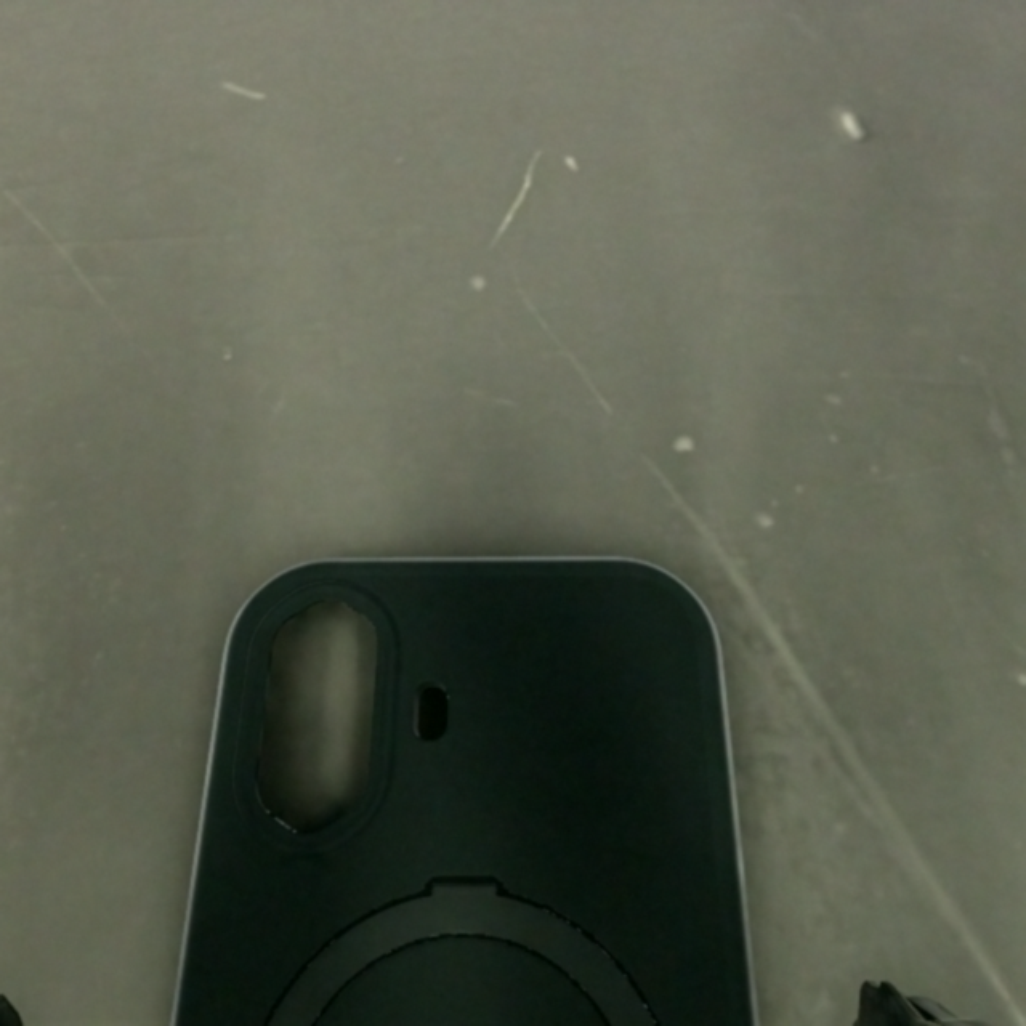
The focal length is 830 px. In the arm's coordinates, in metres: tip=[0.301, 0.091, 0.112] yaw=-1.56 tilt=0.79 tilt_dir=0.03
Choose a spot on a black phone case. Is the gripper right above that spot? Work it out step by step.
Black phone case: at (569, 694)
Where the gripper would land: (457, 943)
Gap right in the picture ≈ 0.015 m
Gap up in the picture ≈ 0.033 m
Picture right, in the arm's axes = (cos(yaw), sin(yaw)) = (cos(-1.56), sin(-1.56)) = (0.011, -1.000)
Picture up, in the arm's axes = (-sin(yaw), cos(yaw)) = (1.000, 0.011)
Move = gap right × picture right + gap up × picture up = 0.015 × (0.011, -1.000) + 0.033 × (1.000, 0.011) = (0.033, -0.015) m
Target = tip + move = (0.301, 0.091) + (0.033, -0.015) = (0.334, 0.076) m
Distance to move = √(0.033² + (-0.015)²) = 0.036 m
Lined up (within 0.02 m)? 0.036 ≥ 0.02, so no
